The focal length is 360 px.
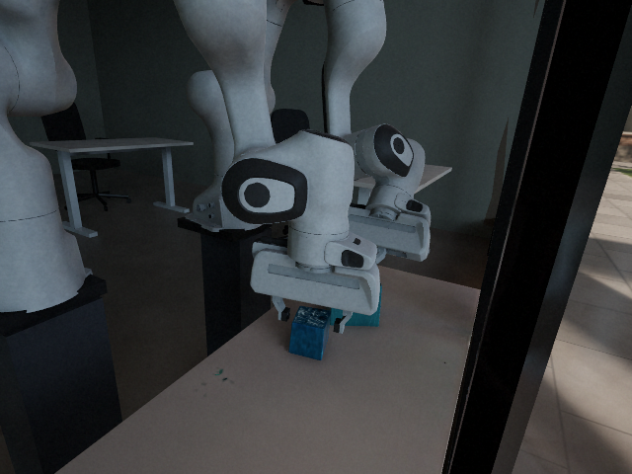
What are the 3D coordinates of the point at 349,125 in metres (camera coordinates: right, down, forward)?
(0.072, -0.241, 0.773)

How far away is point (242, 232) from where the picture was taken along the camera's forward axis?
3.097ft

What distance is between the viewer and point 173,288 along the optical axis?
226.0cm

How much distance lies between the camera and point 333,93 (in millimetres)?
729

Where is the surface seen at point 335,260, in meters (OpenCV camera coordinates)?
(0.027, 0.032, 0.492)

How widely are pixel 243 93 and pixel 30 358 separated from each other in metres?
0.515

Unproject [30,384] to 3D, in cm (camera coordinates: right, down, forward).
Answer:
(-44.2, 22.8, 55.2)

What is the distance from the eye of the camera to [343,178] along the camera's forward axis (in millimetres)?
465

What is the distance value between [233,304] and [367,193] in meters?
1.306

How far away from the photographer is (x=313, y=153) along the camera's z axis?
1.480ft

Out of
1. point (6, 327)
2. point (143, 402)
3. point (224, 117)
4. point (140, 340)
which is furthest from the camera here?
point (140, 340)

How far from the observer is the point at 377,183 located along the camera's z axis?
2.406 ft

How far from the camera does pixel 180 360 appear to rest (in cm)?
163.0

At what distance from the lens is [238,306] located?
994 mm

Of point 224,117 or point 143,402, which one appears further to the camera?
point 143,402

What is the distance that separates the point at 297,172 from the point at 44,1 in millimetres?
377

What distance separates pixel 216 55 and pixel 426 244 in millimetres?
454

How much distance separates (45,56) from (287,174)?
0.379 meters

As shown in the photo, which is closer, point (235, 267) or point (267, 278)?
point (267, 278)

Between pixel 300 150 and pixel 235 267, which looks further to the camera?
pixel 235 267

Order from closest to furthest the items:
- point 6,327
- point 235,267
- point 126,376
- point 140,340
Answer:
point 6,327 < point 235,267 < point 126,376 < point 140,340

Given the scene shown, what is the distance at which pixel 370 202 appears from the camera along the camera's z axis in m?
0.714

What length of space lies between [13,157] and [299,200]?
0.397 metres
